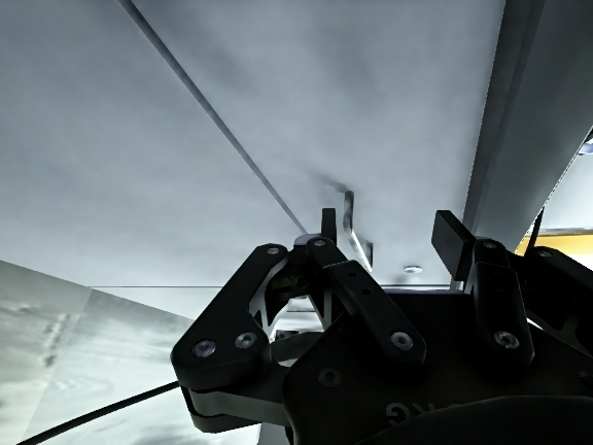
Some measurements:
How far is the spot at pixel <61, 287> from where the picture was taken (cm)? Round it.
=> 72 cm
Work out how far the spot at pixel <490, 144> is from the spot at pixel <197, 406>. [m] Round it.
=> 0.22 m
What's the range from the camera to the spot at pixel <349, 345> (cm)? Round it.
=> 8 cm
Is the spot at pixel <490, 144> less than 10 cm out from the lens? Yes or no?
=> No
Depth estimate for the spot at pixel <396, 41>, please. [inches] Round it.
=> 5 in
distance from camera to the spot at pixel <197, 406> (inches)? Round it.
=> 3 in
